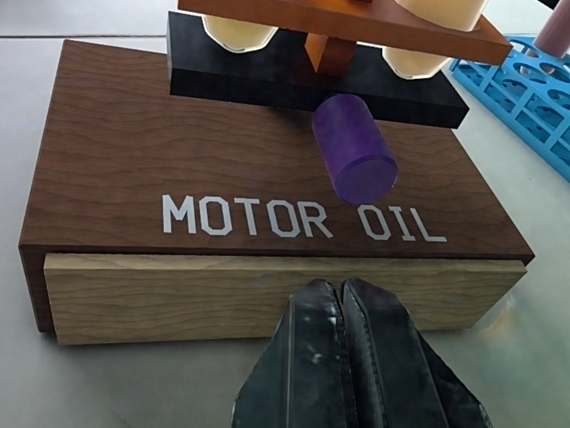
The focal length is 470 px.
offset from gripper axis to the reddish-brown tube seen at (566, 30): right 20.6 cm, then up 3.7 cm
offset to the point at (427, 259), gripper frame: right 3.9 cm, then down 2.6 cm, then forward 6.2 cm
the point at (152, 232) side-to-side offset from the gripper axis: left 5.2 cm
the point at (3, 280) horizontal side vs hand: left
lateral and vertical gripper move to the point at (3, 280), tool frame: left 11.4 cm, then down 3.3 cm
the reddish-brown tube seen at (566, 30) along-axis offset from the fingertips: 33.0 cm
